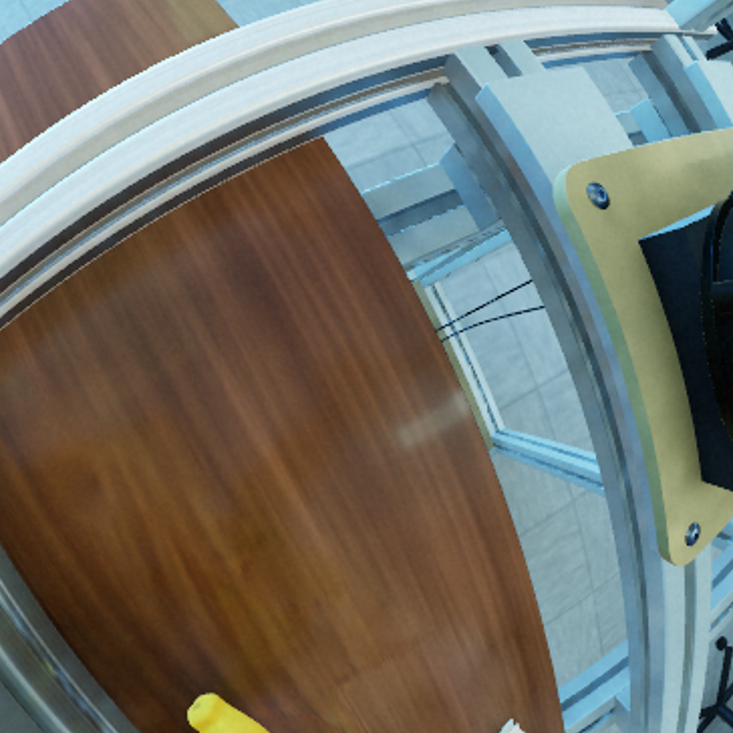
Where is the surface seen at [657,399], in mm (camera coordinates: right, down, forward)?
(95, 6, 127)

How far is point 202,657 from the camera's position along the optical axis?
151mm

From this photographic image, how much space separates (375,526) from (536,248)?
4.93 inches

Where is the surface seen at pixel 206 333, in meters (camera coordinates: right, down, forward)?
(-0.057, -0.013, 0.155)

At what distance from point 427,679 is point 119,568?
14.8 cm

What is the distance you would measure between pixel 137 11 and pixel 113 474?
0.216 metres

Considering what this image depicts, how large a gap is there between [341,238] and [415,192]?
5.1 cm

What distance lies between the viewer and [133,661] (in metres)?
0.145

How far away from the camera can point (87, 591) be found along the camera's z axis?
0.465ft

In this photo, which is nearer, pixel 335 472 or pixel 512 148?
pixel 512 148

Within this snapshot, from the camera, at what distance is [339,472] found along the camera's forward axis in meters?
0.164

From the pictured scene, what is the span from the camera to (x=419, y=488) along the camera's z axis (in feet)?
0.559

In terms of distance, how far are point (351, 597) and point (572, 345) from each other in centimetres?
13.6

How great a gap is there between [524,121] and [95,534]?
0.709ft

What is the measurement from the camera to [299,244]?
0.163m

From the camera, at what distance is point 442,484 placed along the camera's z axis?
0.565 ft

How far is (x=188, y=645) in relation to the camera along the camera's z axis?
15.0 centimetres

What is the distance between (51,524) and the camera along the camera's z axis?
0.458ft

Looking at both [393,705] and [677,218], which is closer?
[677,218]

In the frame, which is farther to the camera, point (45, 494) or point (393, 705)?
point (393, 705)

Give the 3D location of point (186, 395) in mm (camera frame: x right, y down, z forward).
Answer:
(-65, 10, 153)
